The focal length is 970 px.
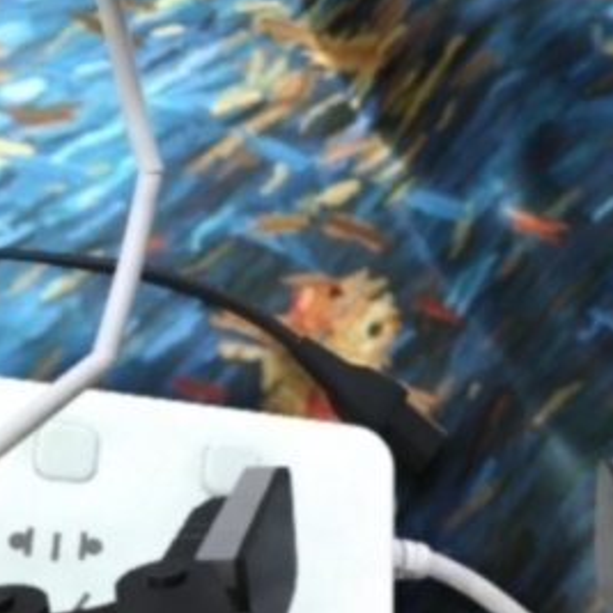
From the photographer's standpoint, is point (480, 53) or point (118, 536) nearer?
point (118, 536)

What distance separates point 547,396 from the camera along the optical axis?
33.4cm

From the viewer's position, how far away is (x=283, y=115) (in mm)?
355

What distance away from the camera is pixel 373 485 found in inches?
10.87

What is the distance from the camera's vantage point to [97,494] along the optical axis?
252 mm

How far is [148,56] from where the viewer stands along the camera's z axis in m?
0.347

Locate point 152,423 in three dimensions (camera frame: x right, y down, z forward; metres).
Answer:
(-0.041, 0.032, 0.264)

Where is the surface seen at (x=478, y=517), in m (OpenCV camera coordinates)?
(0.057, 0.070, 0.314)

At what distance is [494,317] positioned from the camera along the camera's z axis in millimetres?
340

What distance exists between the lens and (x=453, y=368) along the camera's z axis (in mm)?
334

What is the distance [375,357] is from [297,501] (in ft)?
0.246

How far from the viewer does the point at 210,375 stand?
0.299 metres

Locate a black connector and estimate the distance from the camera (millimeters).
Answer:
[350, 400], 302 millimeters

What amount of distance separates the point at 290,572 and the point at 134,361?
0.151 metres

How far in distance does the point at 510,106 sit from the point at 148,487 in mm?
173

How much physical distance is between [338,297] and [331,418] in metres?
0.044
